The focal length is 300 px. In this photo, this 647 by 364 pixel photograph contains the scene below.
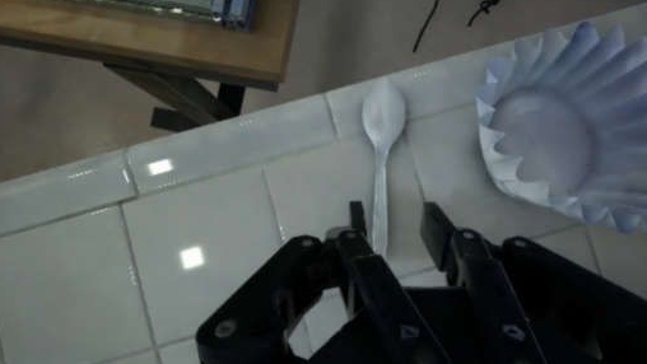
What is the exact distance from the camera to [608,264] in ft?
0.670

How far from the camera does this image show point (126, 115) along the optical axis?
4.023 feet

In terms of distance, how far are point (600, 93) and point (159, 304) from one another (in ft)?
1.157

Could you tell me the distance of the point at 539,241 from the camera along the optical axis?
0.210 meters

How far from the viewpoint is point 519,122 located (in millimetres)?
218

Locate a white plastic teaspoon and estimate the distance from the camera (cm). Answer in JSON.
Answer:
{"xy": [387, 117], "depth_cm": 21.5}

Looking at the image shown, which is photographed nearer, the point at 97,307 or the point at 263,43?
the point at 97,307

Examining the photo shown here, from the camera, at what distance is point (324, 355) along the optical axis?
73 millimetres

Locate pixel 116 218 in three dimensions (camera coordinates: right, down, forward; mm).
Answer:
(-155, 28, 233)

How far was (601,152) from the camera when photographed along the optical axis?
20.7 cm

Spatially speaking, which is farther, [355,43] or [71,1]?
[355,43]

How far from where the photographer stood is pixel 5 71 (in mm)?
1277

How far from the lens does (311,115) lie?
0.749 feet

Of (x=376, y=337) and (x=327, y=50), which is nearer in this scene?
(x=376, y=337)

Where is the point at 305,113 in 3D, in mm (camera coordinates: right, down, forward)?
(-12, -50, 229)

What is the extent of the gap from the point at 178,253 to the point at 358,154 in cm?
15.4

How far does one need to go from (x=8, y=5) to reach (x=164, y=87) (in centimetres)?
21.7

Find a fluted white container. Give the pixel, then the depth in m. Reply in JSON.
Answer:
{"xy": [603, 140], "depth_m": 0.207}

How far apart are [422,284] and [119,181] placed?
0.790ft
